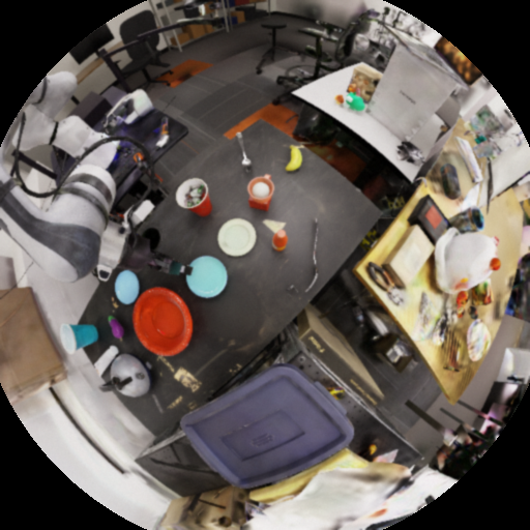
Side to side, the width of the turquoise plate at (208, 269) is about 9.0 cm.
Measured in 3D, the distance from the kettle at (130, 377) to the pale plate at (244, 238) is 49.7 cm.
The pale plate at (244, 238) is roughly 9.5 cm across.
